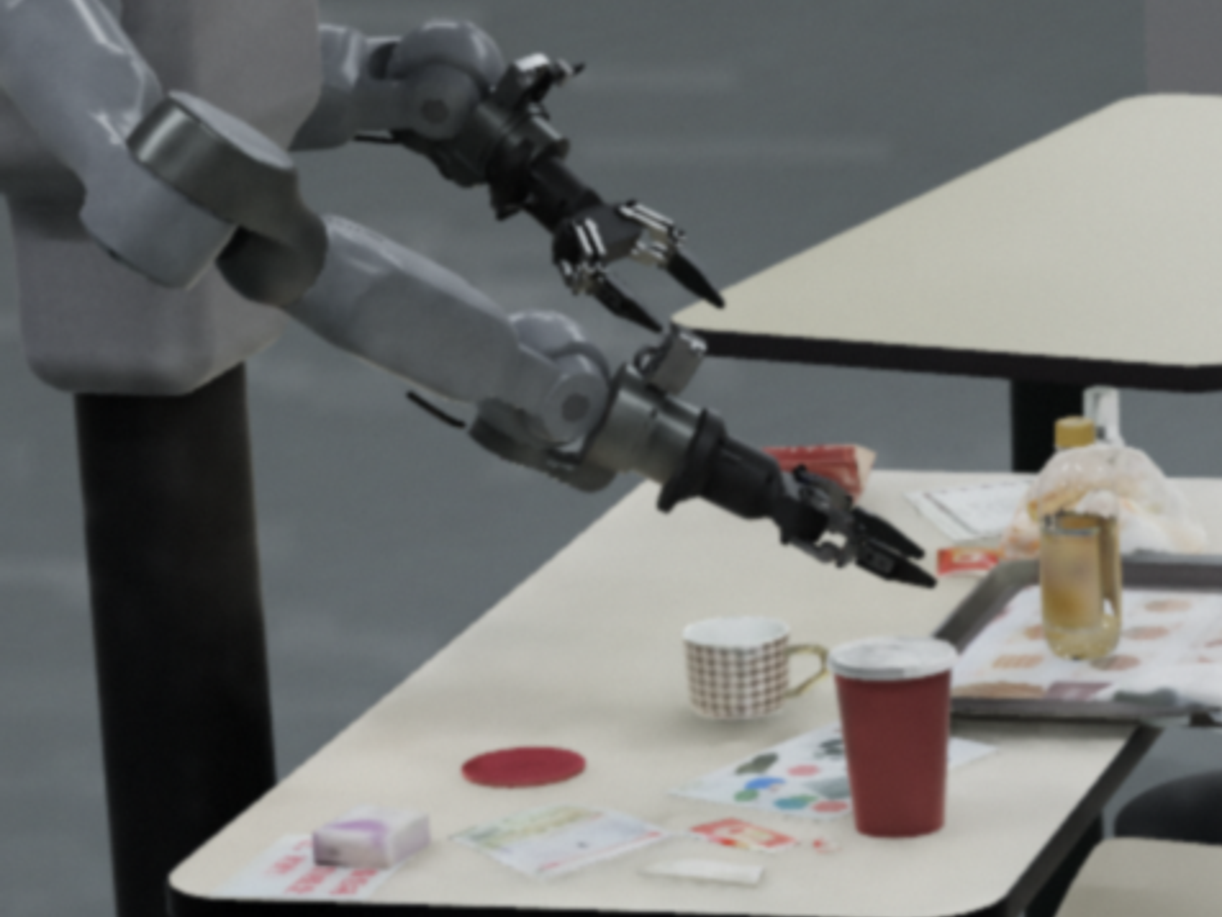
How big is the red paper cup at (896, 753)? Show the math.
Physical size ~ 11.3 cm
Opposite edges: (893, 680), (900, 837)
Apparent size = sqrt((900 - 893)**2 + (837 - 680)**2) = 157 px
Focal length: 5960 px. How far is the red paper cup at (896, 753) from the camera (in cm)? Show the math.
Distance = focal length * physical size / apparent size = 5960 * 11.3 / 157 = 429.0 cm
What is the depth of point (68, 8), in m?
4.055
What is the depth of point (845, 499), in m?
4.263
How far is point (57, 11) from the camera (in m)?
4.053
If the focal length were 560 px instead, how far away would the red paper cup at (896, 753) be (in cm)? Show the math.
Distance = focal length * physical size / apparent size = 560 * 11.3 / 157 = 40.3 cm
